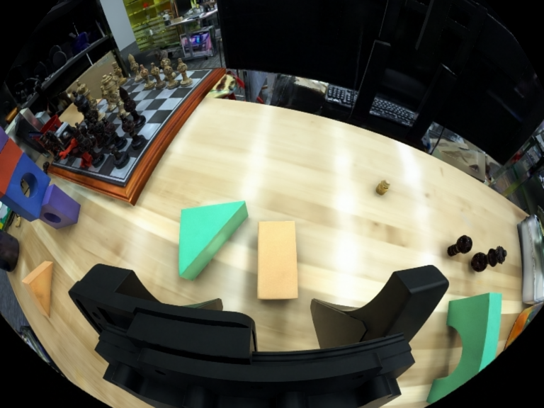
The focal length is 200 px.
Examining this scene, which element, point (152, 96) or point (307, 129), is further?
point (152, 96)

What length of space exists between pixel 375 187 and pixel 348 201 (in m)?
0.05

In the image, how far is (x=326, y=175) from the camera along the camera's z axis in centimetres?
27.3

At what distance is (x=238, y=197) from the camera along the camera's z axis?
0.26m

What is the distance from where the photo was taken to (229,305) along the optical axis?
19.6 cm

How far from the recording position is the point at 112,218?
24.0cm

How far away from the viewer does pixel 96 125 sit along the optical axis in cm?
23.8

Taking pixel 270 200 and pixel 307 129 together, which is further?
pixel 307 129

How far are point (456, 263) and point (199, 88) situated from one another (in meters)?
0.56

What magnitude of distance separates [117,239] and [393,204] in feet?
1.29

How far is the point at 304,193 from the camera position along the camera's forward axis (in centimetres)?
26.0

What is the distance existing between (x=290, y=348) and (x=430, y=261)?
0.707ft

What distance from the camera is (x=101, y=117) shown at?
31.8cm

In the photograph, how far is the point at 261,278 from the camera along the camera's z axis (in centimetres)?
17.5

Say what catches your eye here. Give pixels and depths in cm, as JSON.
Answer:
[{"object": "purple block", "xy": [59, 212], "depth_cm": 19.5}, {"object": "green triangle block", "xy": [205, 234], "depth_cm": 19.5}, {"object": "black bishop", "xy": [129, 102], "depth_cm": 26.0}, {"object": "blue block", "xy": [42, 185], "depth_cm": 17.1}]

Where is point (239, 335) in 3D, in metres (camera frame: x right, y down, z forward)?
(-0.007, 0.028, 0.036)

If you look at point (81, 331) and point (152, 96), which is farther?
point (152, 96)

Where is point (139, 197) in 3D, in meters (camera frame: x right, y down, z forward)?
(-0.196, -0.009, 0.256)
